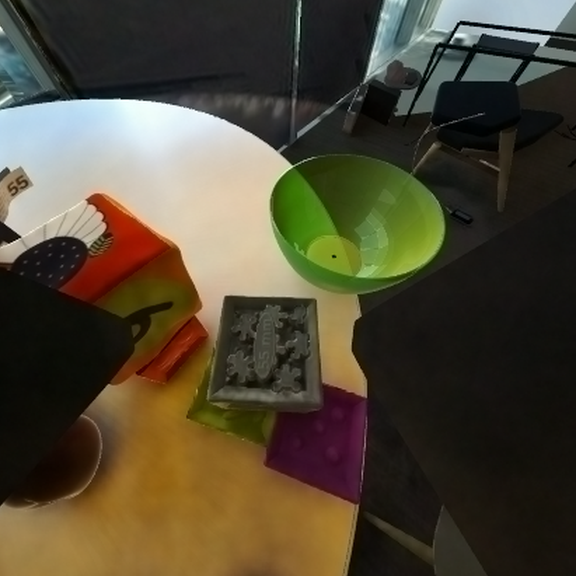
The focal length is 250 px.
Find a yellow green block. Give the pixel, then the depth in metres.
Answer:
(236, 423), 0.167 metres

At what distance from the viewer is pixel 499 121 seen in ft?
4.53

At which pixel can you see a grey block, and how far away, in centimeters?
(269, 362), 12.9 centimeters

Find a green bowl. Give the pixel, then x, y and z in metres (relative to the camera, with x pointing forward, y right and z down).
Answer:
[358, 233], at (0.301, 0.081, -0.071)

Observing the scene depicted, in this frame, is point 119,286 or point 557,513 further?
point 119,286

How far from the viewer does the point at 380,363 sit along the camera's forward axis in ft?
0.23

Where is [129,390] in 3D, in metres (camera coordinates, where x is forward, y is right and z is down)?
(0.215, -0.142, 0.087)

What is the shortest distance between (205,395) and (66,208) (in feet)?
1.11

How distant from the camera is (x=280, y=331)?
14.0 cm

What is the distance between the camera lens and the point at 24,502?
0.477 ft

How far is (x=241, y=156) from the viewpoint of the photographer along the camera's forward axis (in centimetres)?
37.4

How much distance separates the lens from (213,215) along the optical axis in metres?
0.31

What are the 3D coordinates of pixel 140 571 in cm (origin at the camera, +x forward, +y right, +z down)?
(17.3, -9.7, 17.8)

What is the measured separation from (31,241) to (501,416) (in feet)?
0.63

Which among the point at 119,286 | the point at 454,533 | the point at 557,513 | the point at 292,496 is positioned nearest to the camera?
the point at 557,513

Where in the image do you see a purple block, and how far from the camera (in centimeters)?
[316, 447], 16.7 centimeters

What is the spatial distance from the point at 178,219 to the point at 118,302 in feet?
0.73

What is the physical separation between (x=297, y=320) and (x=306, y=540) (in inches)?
6.18

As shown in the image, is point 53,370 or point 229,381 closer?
point 53,370

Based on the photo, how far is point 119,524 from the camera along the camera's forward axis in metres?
0.18

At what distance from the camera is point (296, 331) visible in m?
0.14

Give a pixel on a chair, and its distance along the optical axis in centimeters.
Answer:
[442, 107], 143.1 centimeters
